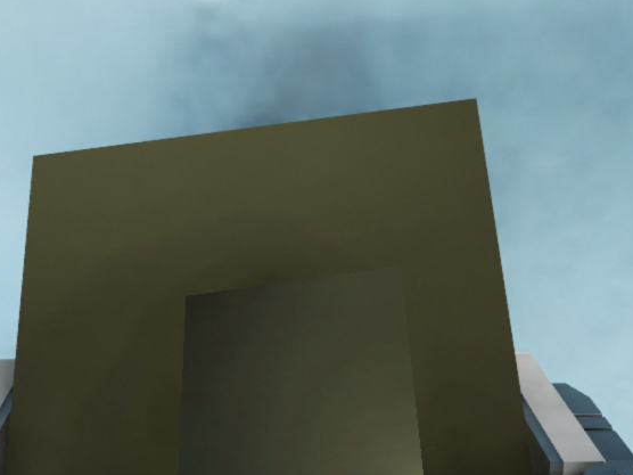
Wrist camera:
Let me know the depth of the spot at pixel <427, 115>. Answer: 144 mm
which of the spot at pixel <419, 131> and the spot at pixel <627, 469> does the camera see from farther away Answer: the spot at pixel <419, 131>
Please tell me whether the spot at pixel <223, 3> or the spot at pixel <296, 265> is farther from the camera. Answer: the spot at pixel <223, 3>
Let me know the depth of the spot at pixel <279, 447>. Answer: 125 mm
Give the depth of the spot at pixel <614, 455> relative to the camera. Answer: 127 mm
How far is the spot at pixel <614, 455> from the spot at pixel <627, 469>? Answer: 17 mm
